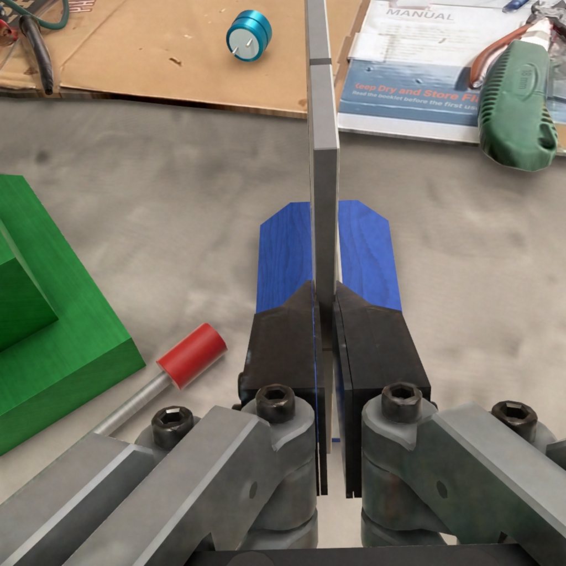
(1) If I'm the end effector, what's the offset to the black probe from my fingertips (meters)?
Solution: left 0.186 / up 0.058 / forward 0.271
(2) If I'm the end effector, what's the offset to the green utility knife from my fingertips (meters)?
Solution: right 0.101 / up 0.027 / forward 0.171
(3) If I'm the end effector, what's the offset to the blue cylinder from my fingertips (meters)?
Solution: left 0.045 / up 0.071 / forward 0.259
